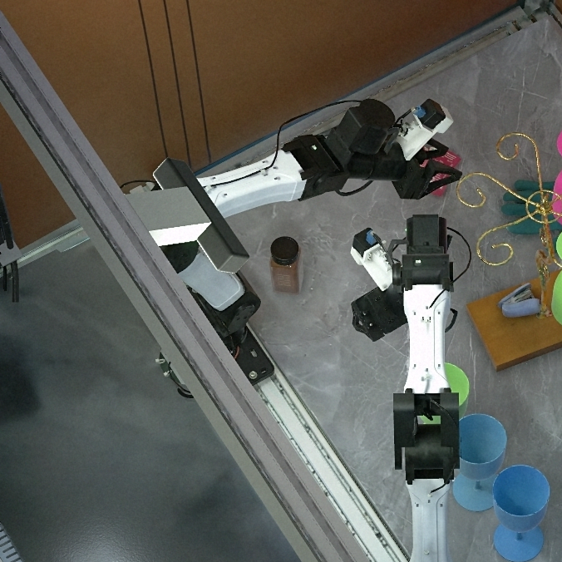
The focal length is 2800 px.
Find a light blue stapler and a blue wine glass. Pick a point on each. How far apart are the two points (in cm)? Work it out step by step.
Light blue stapler: at (512, 301), depth: about 432.8 cm
Blue wine glass: at (523, 510), depth: about 411.8 cm
Gap in the image plane: about 30.8 cm
Depth gap = 432.8 - 411.8 = 21.0 cm
Distance = sqrt(gap in the image plane^2 + depth gap^2) = sqrt(30.8^2 + 21.0^2) = 37.3 cm
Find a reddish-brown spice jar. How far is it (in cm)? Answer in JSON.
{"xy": [283, 283], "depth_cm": 435.3}
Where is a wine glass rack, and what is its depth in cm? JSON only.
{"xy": [540, 332], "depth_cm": 432.4}
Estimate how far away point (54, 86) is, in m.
4.151
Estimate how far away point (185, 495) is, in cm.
421.5
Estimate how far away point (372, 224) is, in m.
4.450
